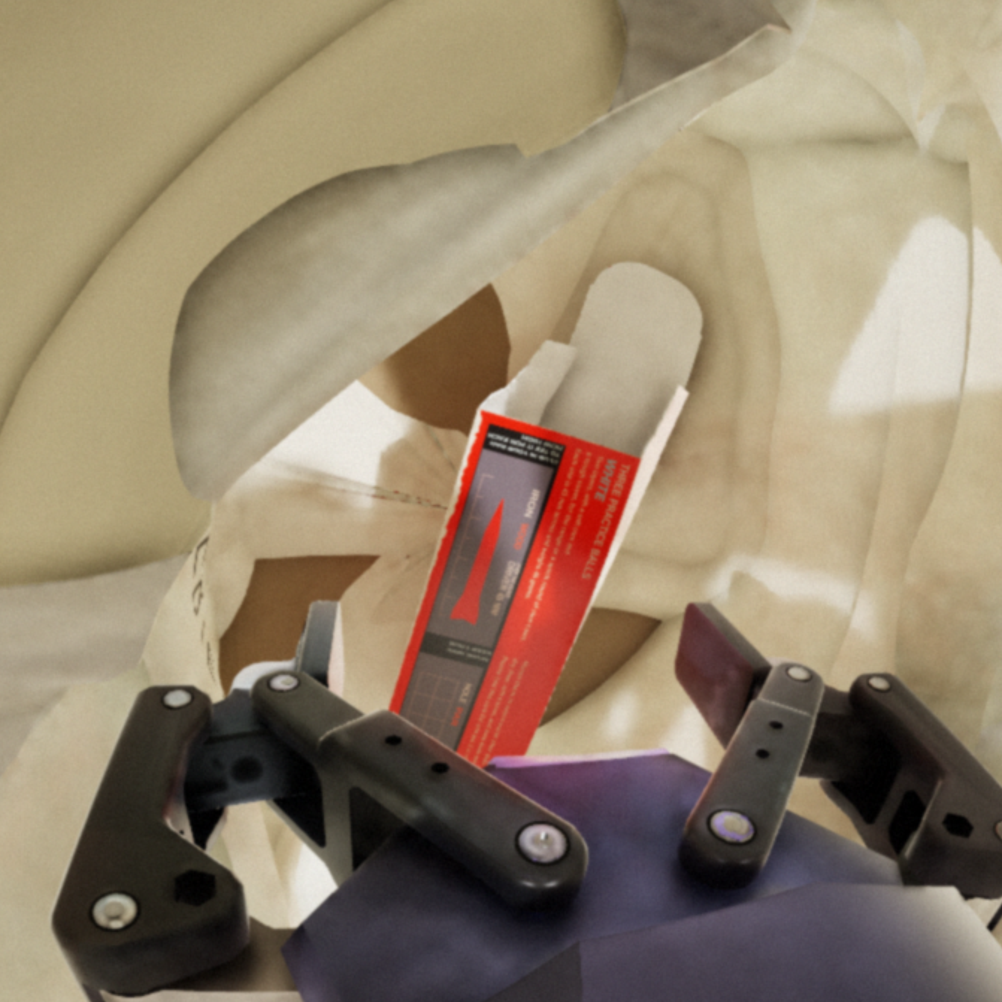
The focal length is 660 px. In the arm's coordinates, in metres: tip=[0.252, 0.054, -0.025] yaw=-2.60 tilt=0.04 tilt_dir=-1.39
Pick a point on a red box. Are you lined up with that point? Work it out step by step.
Red box: at (487, 583)
Going straight down, the gripper lands at: (505, 605)
Offset right in the picture: about -0.004 m
Offset up in the picture: about 0.006 m
Picture right, in the arm's axes = (cos(yaw), sin(yaw)) = (cos(-2.60), sin(-2.60)) = (-0.857, -0.516)
Picture up, in the arm's axes = (-sin(yaw), cos(yaw)) = (0.516, -0.857)
Move = offset right * picture right + offset up * picture up = -0.004 * (-0.857, -0.516) + 0.006 * (0.516, -0.857) = (0.007, -0.003) m
Target = tip + move = (0.252, 0.054) + (0.007, -0.003) = (0.259, 0.051) m
Distance to move = sqrt(0.007^2 + (-0.003)^2) = 0.008 m
Lined up (within 0.02 m)? 0.008 < 0.02, so yes
